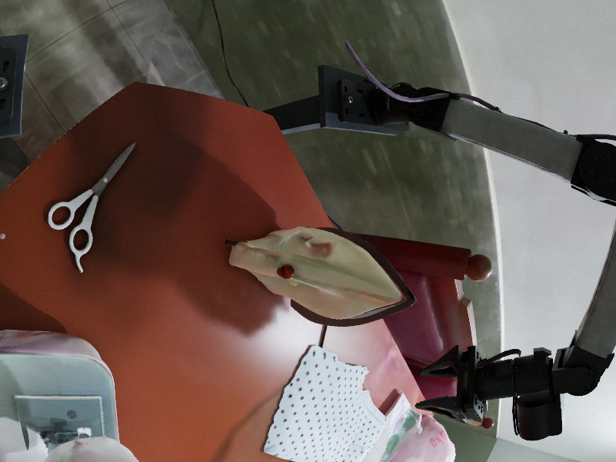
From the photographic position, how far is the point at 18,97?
0.205 metres

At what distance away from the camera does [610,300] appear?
0.841 ft

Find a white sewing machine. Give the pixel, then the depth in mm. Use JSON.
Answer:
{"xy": [43, 411], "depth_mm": 176}

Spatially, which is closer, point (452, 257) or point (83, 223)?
point (83, 223)

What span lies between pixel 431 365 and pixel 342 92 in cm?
44.4

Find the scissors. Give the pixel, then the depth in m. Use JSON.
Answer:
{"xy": [76, 204], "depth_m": 0.268}

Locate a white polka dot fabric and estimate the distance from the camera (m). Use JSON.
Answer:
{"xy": [320, 413], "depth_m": 0.536}

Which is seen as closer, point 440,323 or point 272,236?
point 272,236

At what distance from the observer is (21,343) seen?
18.2cm

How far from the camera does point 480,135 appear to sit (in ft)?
1.251

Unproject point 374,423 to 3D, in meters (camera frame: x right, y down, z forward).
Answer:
(0.156, 0.471, 0.685)

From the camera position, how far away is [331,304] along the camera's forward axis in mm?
303

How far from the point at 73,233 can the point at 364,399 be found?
652mm

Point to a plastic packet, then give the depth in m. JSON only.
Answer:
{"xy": [392, 442], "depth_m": 0.772}

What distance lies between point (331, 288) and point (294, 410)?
34.7 cm

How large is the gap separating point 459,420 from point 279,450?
1.023 ft

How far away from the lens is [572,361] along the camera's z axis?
281 millimetres

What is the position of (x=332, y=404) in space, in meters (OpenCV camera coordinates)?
(0.044, 0.334, 0.563)

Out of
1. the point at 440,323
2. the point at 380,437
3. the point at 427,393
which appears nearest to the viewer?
the point at 440,323

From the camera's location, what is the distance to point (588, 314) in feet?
0.932

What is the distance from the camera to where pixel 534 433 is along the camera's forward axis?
30.9 centimetres

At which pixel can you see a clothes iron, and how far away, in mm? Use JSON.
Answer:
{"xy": [339, 284], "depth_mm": 269}
